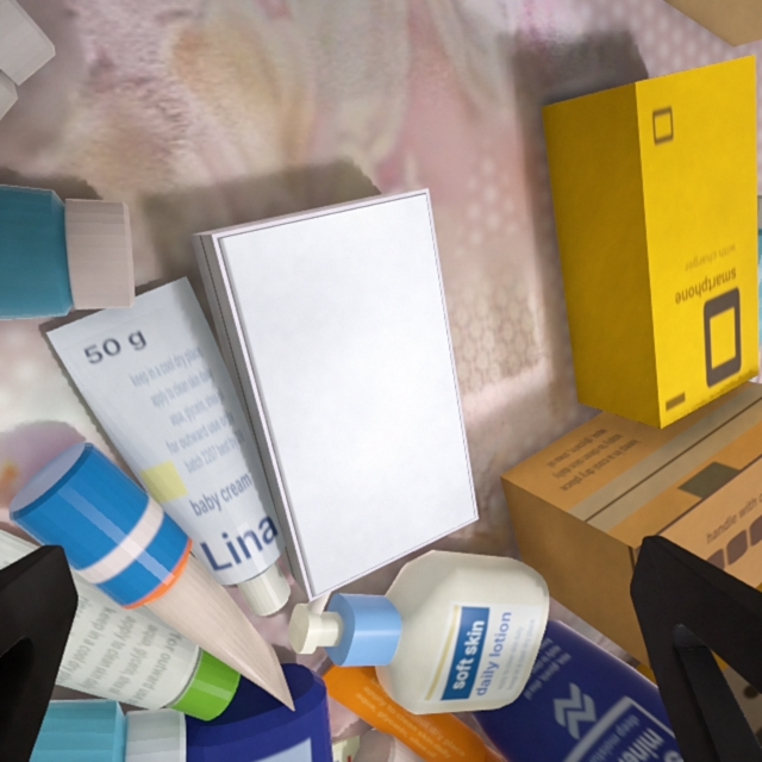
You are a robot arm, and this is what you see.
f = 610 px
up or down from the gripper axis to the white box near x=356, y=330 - down
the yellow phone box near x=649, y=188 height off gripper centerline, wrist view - 2.6 cm up
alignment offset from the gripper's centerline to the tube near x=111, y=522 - 9.2 cm left and 7.1 cm down
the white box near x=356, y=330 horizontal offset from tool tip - 0.1 cm left
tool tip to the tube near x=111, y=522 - 15.1 cm
